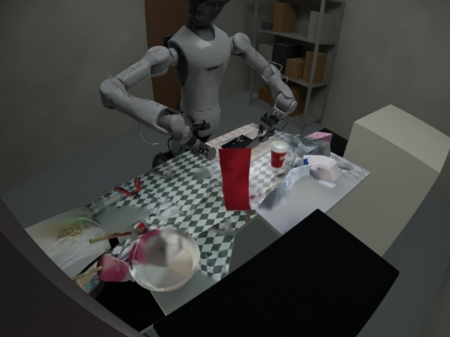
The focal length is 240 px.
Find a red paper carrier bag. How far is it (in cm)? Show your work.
Location: (232, 173)
Edge pixels: (222, 179), (248, 179)
Size in the image = 248 - 222 = 26 px
True size: about 10.2 cm
Distance from the camera = focal length * true size / size in the image = 240 * 10.2 / 26 = 94.2 cm
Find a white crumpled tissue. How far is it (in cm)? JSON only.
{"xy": [168, 208], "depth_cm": 95.0}
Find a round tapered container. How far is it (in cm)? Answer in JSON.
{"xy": [157, 263], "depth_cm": 74.6}
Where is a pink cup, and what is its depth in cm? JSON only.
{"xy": [108, 263], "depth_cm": 62.5}
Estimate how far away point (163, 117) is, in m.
0.890
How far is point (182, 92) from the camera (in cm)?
122.2
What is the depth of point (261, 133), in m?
1.248
